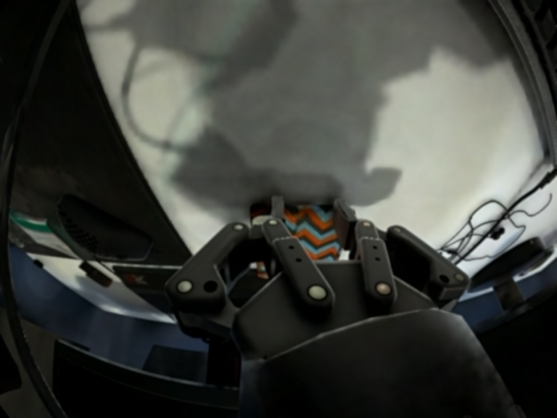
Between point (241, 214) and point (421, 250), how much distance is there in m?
0.134

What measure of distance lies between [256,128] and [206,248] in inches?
2.88

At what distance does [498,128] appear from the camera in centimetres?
11.5

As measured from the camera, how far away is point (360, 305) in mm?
78

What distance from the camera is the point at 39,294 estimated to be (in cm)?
31.3

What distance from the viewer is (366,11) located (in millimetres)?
78

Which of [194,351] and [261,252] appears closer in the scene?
[261,252]

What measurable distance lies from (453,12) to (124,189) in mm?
250

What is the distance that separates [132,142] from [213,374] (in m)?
0.306

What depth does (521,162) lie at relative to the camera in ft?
0.443

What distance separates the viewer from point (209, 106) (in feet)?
0.388

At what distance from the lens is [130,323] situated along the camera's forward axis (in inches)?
21.46

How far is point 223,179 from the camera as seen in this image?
159 mm

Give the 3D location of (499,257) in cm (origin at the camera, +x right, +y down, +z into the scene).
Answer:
(38.8, 8.6, 27.6)

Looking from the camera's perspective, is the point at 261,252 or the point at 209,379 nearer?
the point at 261,252

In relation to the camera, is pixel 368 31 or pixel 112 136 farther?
pixel 112 136

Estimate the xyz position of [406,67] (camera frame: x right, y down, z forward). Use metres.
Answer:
(0.069, -0.076, 0.098)
